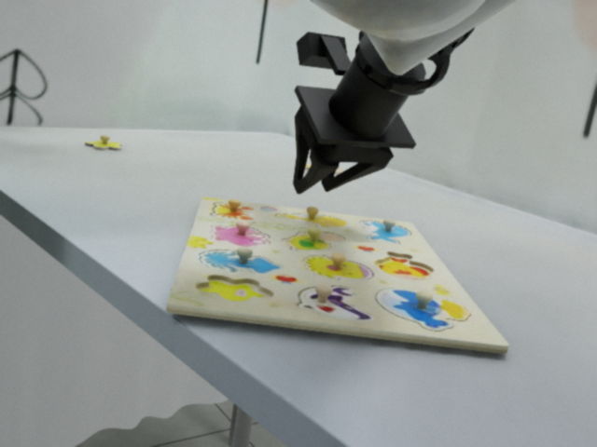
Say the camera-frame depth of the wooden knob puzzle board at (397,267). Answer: ~580 mm
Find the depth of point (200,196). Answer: ~725 mm
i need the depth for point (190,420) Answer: ~1636 mm
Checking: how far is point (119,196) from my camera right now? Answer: ~678 mm
